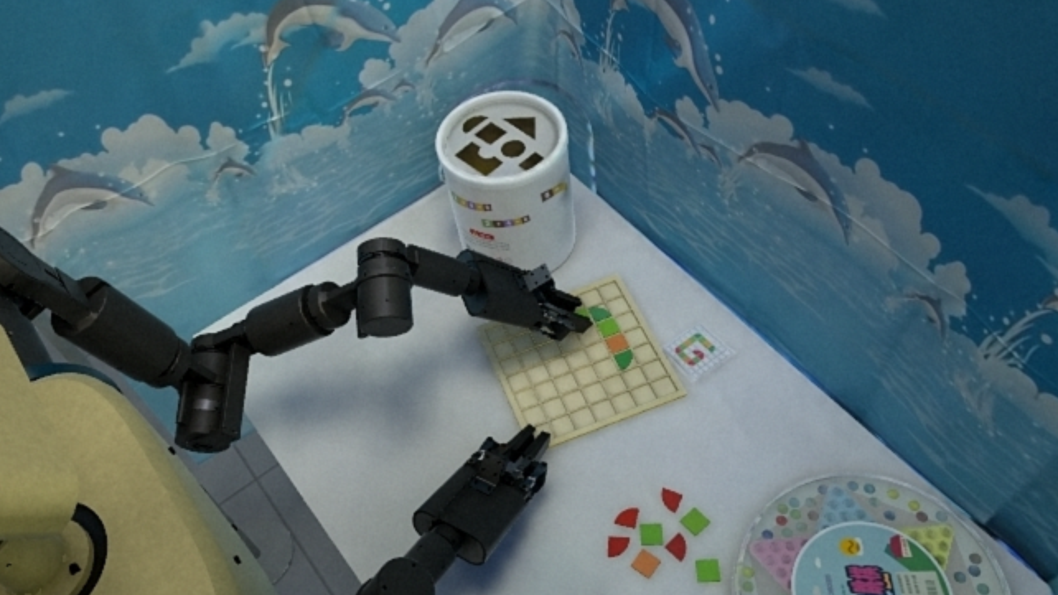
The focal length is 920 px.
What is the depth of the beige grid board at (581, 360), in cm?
128.7
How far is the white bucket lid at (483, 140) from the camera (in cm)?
125.2
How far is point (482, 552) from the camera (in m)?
1.01
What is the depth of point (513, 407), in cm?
123.6
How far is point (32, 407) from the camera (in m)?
0.49
